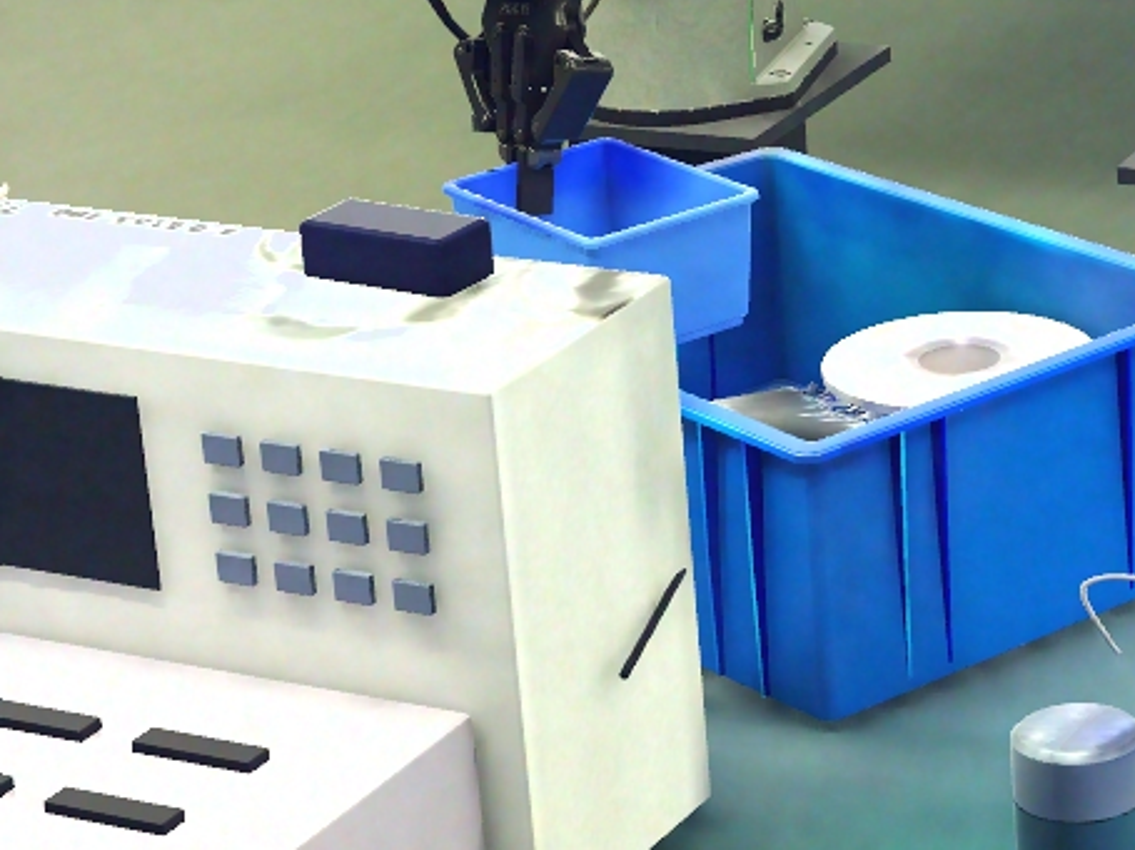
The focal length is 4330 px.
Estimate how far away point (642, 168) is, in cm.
248.0
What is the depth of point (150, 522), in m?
2.17
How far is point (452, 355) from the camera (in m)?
2.10
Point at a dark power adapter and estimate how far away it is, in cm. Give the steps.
Pixel: (442, 240)
Opposite edges: (299, 233), (493, 262)
Span in pixels = sqrt((493 - 299)^2 + (262 - 233)^2) = 196 px
True span: about 10.2 cm
Distance from the camera = focal length * true span / span in pixels = 4330 * 10.2 / 196 = 225.3 cm
